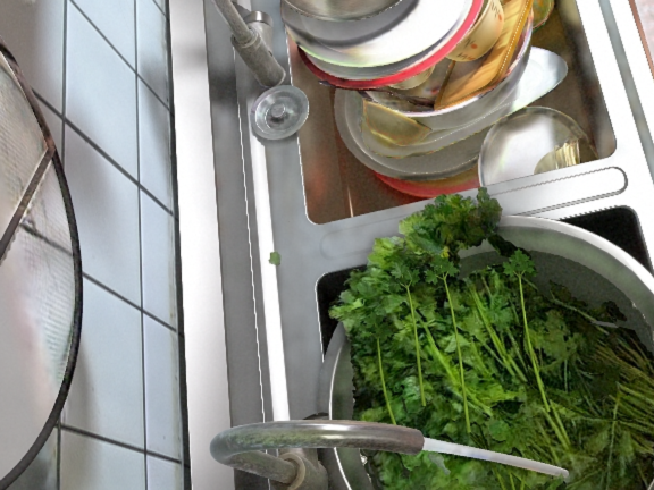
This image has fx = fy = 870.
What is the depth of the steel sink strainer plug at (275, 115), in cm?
120.7
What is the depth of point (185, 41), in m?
1.130
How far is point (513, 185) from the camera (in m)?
1.105
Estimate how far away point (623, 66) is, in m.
1.136
